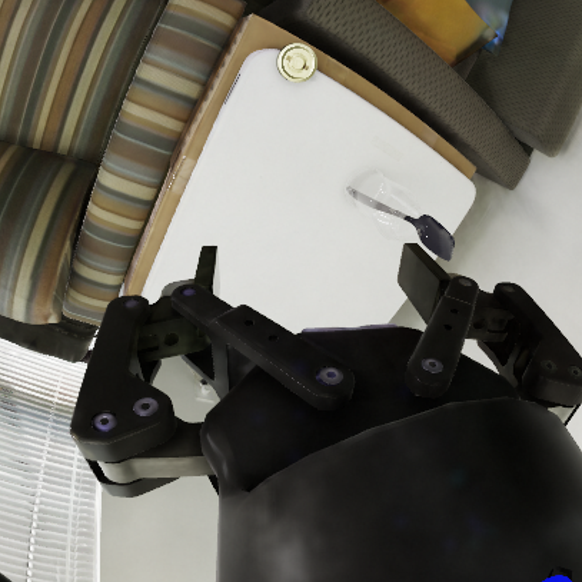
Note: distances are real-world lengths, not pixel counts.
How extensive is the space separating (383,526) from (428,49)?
787mm

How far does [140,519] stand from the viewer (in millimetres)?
719

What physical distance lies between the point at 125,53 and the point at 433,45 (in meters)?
0.694

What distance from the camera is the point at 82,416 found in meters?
0.066

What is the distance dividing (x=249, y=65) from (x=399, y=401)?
544mm

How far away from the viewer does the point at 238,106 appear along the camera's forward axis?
506 millimetres

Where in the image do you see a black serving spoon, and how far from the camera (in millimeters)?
(425, 223), 532 millimeters

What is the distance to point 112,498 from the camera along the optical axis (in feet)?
2.359

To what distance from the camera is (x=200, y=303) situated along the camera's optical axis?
0.107m

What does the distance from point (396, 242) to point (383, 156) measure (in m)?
0.204

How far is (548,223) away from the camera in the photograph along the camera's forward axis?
0.768 meters

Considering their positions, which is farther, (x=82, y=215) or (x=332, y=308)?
(x=82, y=215)

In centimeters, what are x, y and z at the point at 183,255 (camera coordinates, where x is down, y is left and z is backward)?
(-6.5, 19.6, -63.8)

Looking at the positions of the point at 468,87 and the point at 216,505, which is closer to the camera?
the point at 468,87

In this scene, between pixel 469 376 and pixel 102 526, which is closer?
pixel 469 376

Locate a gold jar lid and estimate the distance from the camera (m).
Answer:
[291, 67], 0.483 m

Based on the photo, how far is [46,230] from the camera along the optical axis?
1.829 ft

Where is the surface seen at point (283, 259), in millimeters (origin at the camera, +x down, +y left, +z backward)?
(-62, 14, -708)

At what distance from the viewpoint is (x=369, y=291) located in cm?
83.1
